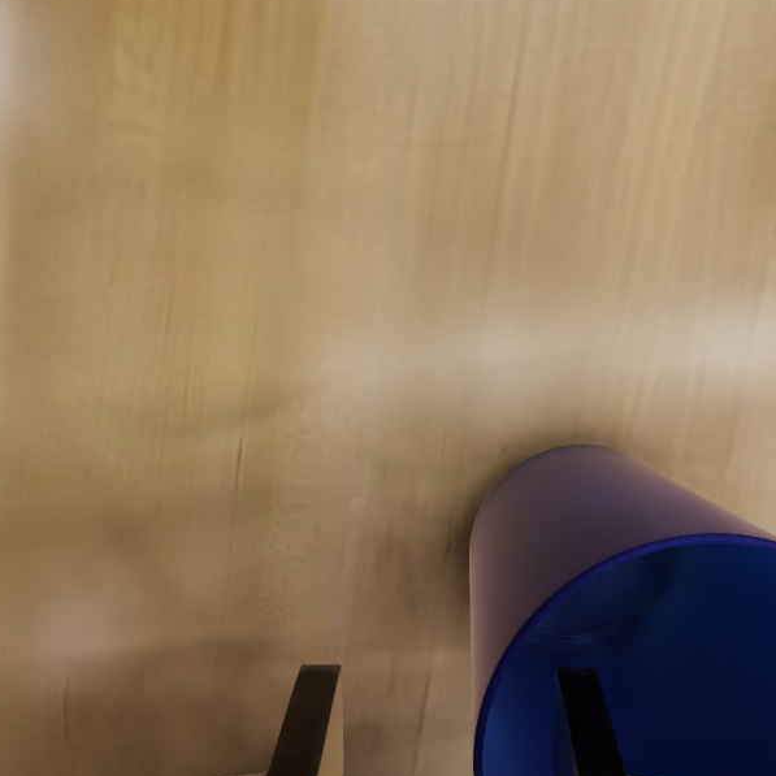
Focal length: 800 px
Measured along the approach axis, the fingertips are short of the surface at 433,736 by 88 mm.
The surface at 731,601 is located 95 mm from the end effector's fingertips.
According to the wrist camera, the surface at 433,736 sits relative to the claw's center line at 67 mm down.
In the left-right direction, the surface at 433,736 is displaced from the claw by 4 mm to the left.
